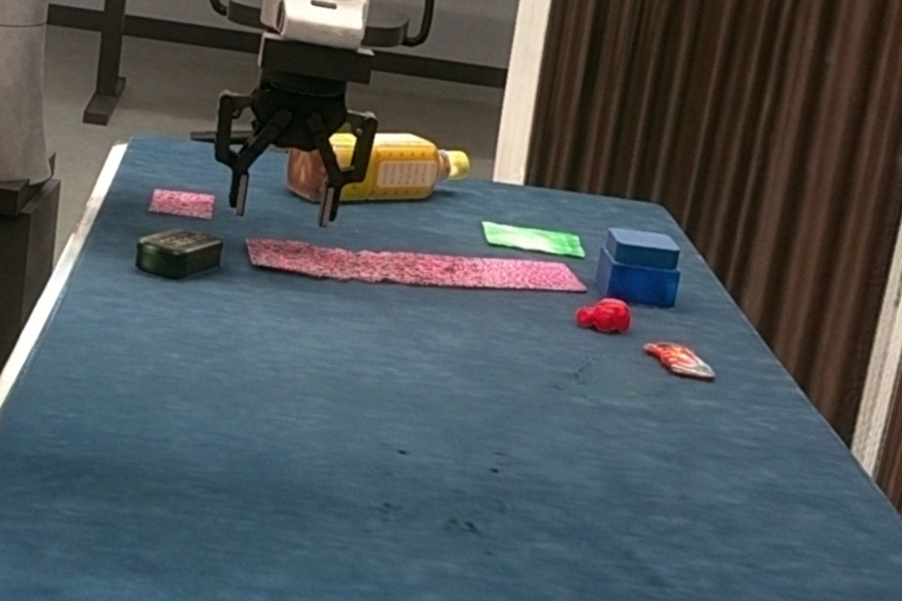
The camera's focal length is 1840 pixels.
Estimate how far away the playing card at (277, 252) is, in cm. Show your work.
True size ≈ 5.6 cm
Edge pixels: (249, 249), (314, 256)
Size in pixels = √((314 − 249)² + (256 − 249)²) = 65 px
Depth = focal length × true size / size in pixels = 1840 × 5.6 / 65 = 158.5 cm
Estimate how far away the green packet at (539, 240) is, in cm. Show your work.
True size ≈ 9.4 cm
Edge pixels: (484, 232), (579, 246)
Size in pixels = √((579 − 484)² + (246 − 232)²) = 96 px
Depth = focal length × true size / size in pixels = 1840 × 9.4 / 96 = 180.2 cm
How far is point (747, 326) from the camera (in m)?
1.628
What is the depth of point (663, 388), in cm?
141.3
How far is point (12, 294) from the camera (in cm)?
163.3
